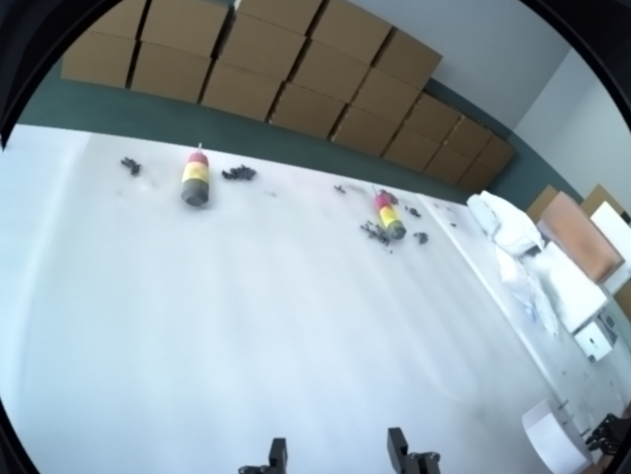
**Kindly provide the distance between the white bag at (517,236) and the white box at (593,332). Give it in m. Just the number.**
0.446

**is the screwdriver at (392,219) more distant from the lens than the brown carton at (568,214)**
No.

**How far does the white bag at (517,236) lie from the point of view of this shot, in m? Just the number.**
1.053

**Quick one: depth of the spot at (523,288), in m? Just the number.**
0.938

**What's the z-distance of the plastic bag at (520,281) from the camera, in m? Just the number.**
0.947

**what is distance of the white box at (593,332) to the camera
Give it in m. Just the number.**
0.861

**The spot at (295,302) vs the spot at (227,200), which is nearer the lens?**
spot at (295,302)

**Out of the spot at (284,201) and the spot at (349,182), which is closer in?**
spot at (284,201)

